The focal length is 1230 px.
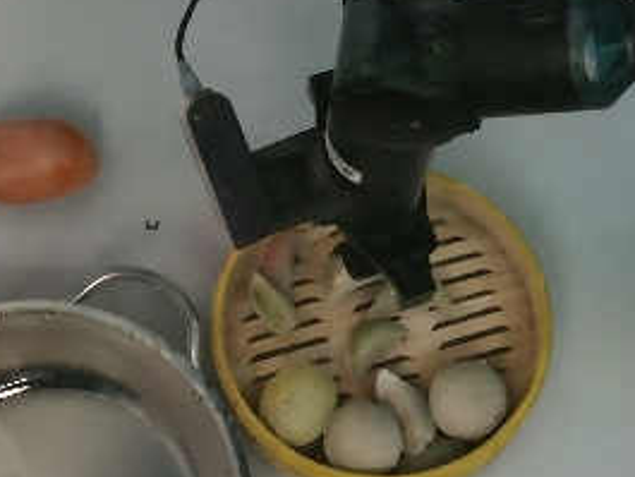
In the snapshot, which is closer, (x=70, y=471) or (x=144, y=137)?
(x=70, y=471)

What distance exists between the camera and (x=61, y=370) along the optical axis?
842 millimetres

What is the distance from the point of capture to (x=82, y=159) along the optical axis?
85.4 centimetres

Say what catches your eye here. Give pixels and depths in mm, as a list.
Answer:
- yellow green round food (291, 411): 766 mm
- pale green dumpling (269, 305): 819 mm
- beige round bun (470, 399): 769 mm
- potato (10, 168): 842 mm
- yellow rimmed steamer basket (475, 224): 850 mm

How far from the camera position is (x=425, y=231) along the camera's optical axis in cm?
67.6

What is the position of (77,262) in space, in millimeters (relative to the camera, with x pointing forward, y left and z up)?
(877, 167, -17)

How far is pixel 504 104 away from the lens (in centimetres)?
51.7

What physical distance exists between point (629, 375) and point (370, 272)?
0.821 ft

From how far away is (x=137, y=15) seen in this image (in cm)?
94.3

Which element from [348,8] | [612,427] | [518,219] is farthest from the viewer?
[518,219]

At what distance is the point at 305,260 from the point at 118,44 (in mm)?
232

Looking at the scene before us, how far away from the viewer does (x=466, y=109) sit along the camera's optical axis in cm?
52.3

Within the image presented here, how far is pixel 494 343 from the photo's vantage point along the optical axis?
0.821 m

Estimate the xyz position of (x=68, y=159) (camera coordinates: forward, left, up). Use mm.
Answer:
(846, 168, 53)

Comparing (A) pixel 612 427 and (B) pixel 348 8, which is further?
(A) pixel 612 427

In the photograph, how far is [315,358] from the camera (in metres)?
0.821

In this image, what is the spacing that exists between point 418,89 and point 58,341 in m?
0.397

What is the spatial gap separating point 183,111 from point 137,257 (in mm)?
234
